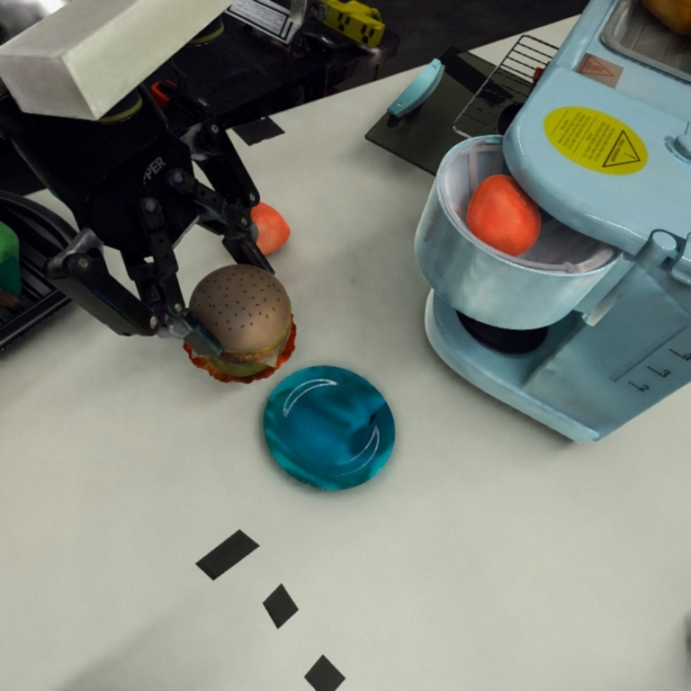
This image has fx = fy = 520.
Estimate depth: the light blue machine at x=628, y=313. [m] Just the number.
0.315
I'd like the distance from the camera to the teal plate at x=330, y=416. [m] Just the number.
0.418
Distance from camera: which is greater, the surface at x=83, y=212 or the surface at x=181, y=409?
surface at x=181, y=409
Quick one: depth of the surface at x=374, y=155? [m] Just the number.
0.602
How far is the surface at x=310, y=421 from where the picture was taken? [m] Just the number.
0.412
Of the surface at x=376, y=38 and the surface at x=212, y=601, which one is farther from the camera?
surface at x=376, y=38
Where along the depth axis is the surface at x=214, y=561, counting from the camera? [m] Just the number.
0.352
